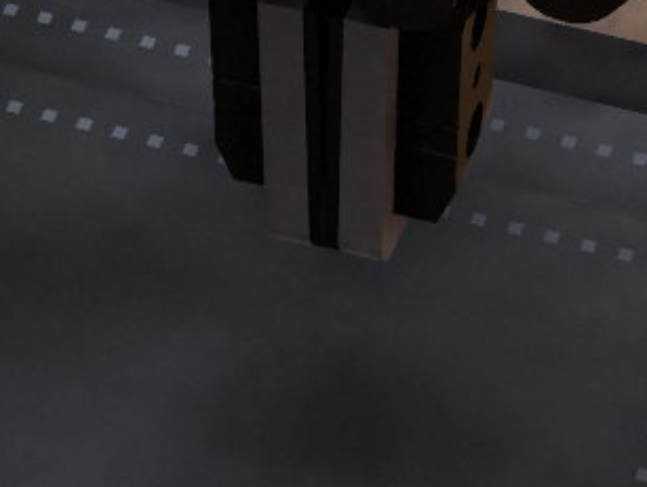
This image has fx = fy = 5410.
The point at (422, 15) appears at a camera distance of 22.3 in.
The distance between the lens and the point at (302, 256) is 24.8 in.
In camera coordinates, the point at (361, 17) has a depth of 22.5 in.
